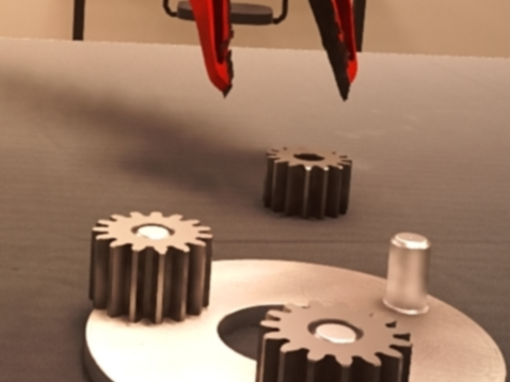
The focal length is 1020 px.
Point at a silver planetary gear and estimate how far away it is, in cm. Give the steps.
Pixel: (290, 188)
Endpoints: (264, 180), (349, 186)
Span in the image = √((349 − 264)² + (186 − 180)²) = 85 px
Real span ≈ 4.1 cm
Depth = focal length × real span ÷ span in the image = 1020 × 4.1 ÷ 85 = 49.2 cm
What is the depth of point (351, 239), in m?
0.46
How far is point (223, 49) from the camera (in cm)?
51.3
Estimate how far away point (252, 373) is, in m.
0.31
